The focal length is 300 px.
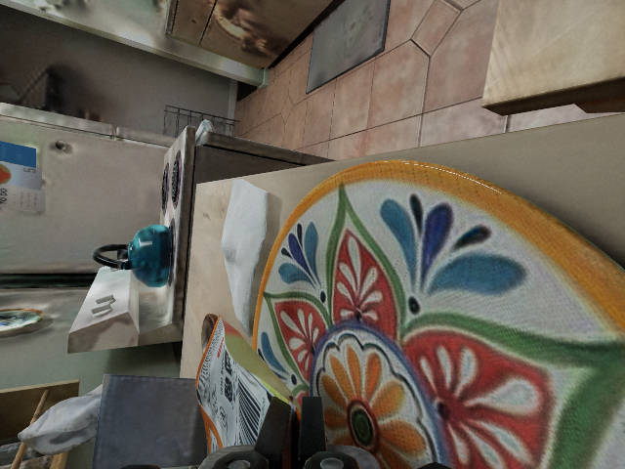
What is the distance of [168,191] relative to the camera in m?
1.204

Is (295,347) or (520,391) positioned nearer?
(520,391)

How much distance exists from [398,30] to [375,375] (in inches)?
67.52

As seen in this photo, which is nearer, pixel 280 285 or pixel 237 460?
pixel 237 460

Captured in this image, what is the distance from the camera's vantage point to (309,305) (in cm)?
20.7

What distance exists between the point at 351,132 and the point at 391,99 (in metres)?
0.317

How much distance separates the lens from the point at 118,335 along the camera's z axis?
0.817 m

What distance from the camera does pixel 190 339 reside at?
61.3cm

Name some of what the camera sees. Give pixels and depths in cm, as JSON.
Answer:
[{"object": "blue kettle", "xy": [141, 254], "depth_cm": 86.9}, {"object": "white paper towel", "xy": [245, 223], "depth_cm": 32.6}]

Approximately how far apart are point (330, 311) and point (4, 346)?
119.8 centimetres

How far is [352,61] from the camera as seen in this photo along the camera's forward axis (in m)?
1.742

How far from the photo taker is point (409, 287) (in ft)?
0.433

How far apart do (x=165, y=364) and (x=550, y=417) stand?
1.006m

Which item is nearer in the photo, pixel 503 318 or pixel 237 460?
pixel 237 460

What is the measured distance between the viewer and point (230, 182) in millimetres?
426

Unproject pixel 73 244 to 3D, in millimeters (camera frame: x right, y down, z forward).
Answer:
(-1119, 48, 1407)

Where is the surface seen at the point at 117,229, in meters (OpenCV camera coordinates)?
(-0.965, -0.027, 1.487)

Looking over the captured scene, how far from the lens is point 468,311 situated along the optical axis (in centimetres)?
10.5
